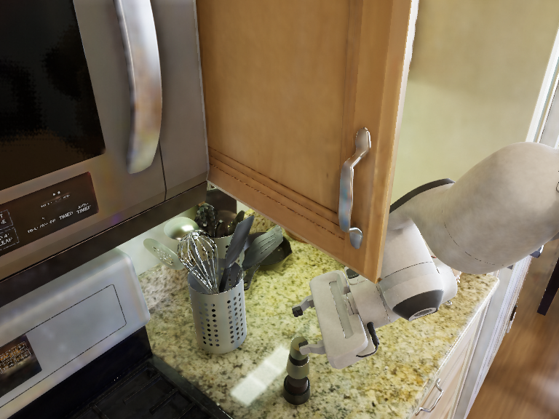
| measured depth of the stove grate at (192, 405) | 85.4 cm |
| depth offset the dark utensil at (209, 218) relative to the pepper mill at (297, 392) | 15.6 cm |
| the slotted turner at (251, 254) range from camera | 95.9 cm |
| depth reading for the utensil holder at (203, 315) | 96.1 cm |
| the dark spatula at (234, 252) depth | 98.4 cm |
| distance camera to the spot at (466, 328) | 108.0 cm |
